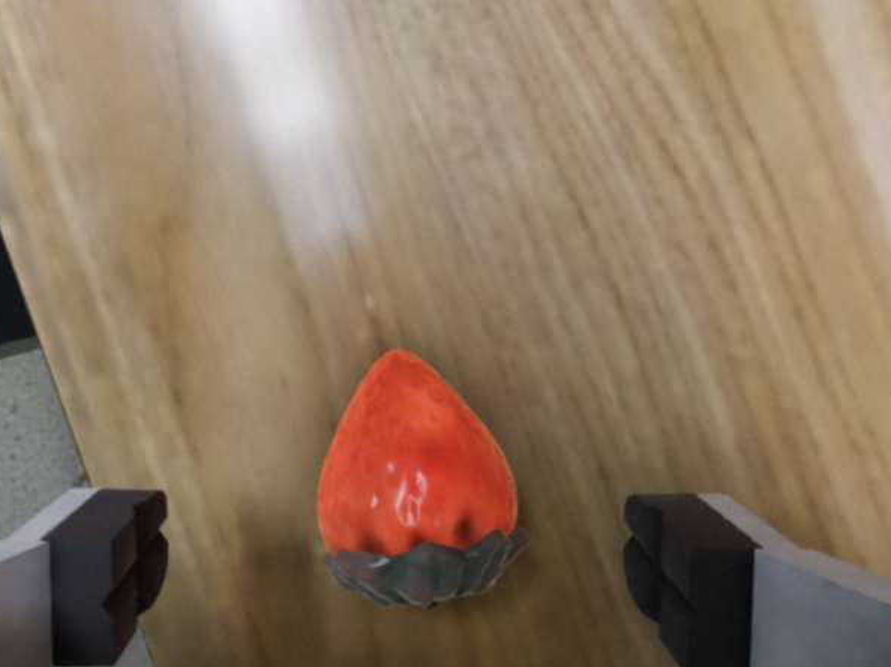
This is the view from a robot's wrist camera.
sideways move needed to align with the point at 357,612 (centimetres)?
0.8 cm left.
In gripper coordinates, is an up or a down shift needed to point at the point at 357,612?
Down.
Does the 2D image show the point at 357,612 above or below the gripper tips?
Below.
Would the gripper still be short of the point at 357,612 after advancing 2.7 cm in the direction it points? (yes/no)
Yes.
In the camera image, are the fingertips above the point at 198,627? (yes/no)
Yes.
